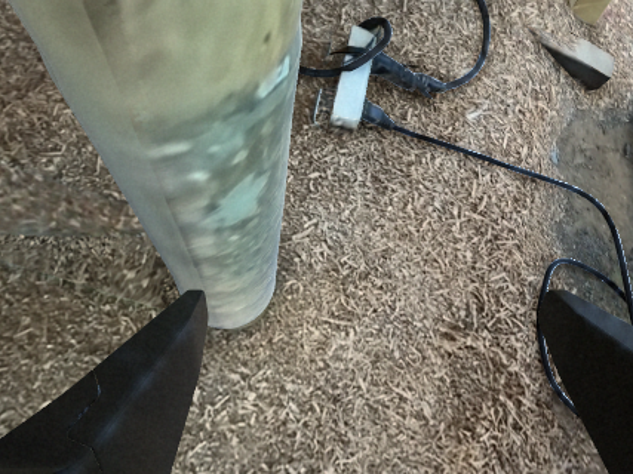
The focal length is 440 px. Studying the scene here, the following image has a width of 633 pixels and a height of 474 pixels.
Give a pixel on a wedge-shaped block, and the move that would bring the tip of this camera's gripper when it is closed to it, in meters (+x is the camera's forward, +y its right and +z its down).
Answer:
(593,68), offset (0.408, 0.312, -0.216)

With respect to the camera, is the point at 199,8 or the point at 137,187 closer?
the point at 199,8

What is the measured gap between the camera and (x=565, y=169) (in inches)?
20.03

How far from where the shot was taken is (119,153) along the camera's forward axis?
12.5 centimetres

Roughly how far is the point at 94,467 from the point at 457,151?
458 millimetres

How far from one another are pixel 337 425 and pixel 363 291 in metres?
0.121

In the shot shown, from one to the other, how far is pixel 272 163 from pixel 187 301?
6.9 centimetres

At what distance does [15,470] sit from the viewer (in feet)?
0.183

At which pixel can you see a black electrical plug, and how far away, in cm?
[381,64], 45.4 cm

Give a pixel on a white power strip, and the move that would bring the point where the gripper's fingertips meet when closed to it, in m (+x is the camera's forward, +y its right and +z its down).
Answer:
(338,123), offset (0.326, 0.007, -0.132)

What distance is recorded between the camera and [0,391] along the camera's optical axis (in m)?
0.354

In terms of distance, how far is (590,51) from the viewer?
0.537 m

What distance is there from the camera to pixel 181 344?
0.302ft

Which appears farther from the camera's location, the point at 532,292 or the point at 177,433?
the point at 532,292

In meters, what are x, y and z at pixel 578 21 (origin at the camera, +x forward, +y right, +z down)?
(0.559, 0.332, -0.273)

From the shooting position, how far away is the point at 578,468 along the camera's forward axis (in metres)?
0.392

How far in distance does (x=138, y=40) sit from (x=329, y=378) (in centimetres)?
34.9

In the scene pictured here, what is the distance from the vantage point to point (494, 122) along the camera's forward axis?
1.584ft

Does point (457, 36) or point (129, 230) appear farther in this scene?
point (457, 36)

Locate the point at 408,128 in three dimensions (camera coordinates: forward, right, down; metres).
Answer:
(0.469, 0.098, -0.116)
